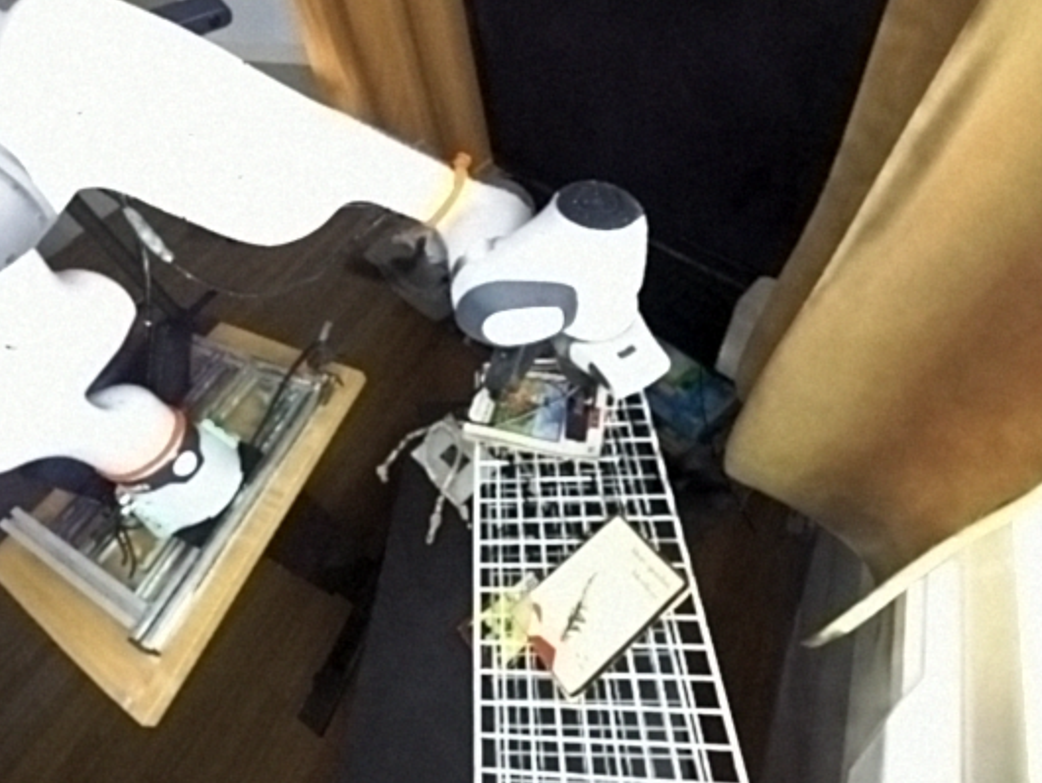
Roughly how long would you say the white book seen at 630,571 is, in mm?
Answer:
177
